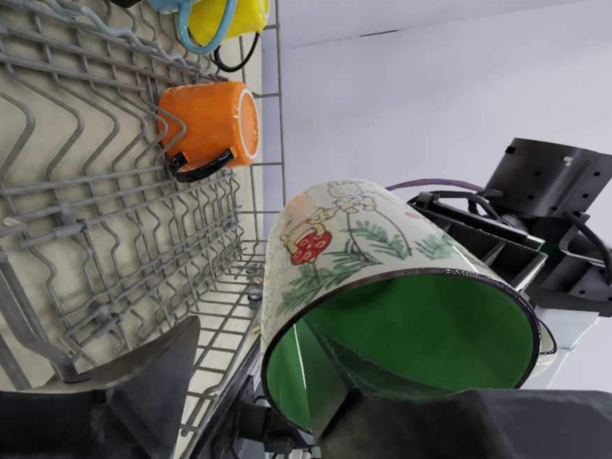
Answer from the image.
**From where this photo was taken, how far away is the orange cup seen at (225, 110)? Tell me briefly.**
Maybe 27.0 cm.

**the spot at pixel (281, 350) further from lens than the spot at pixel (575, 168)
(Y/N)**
N

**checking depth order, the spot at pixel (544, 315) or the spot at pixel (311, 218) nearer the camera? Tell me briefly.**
The spot at pixel (311, 218).

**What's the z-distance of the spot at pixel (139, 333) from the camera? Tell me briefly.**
Roughly 23.0 cm.

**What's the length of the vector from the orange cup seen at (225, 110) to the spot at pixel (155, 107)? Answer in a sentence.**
The distance is about 6.7 cm.

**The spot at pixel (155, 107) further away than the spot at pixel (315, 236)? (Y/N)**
Y

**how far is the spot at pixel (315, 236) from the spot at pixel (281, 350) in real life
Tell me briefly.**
Looks like 7.0 cm.

